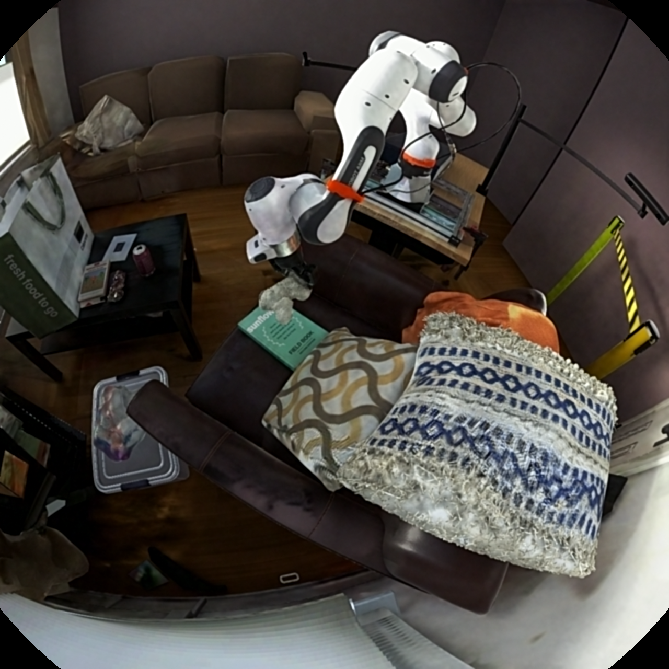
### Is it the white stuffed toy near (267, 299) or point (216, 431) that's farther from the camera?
The white stuffed toy near (267, 299).

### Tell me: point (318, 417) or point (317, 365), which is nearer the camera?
Point (318, 417).

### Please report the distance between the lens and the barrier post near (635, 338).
About 541 mm.

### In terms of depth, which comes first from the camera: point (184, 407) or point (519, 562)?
Point (519, 562).

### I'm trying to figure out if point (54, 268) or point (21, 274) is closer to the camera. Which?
Point (21, 274).

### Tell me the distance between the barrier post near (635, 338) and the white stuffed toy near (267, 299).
About 1055 mm.

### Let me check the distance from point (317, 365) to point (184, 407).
About 332 mm.

